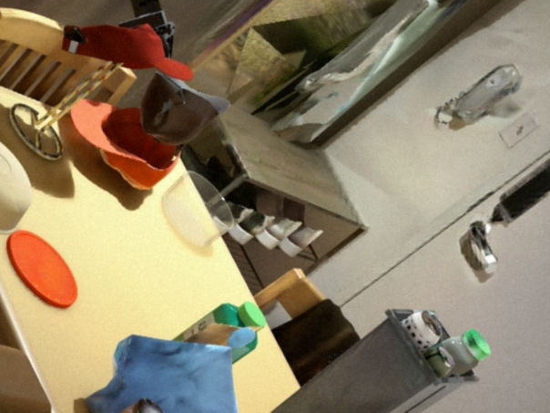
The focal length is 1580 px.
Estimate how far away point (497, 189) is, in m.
4.675
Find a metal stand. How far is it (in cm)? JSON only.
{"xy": [59, 154], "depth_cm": 302.4}
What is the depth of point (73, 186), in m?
3.005
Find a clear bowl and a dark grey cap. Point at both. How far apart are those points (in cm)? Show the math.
Clear bowl: at (203, 213), depth ≈ 322.3 cm
Dark grey cap: at (187, 118), depth ≈ 311.8 cm
Gap in the image plane ≈ 19.2 cm
Depth gap = 322.3 − 311.8 = 10.5 cm
Straight-line distance = √(gap in the image plane² + depth gap²) = √(19.2² + 10.5²) = 21.9 cm
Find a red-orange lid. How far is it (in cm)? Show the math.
Position in the image: (57, 275)
Edge pixels: (12, 233), (71, 305)
Apparent size = √((71 − 12)² + (305 − 233)²) = 93 px
True size ≈ 15.7 cm
Depth = focal length × true size ÷ apparent size = 1580 × 15.7 ÷ 93 = 266.7 cm
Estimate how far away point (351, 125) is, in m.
5.044
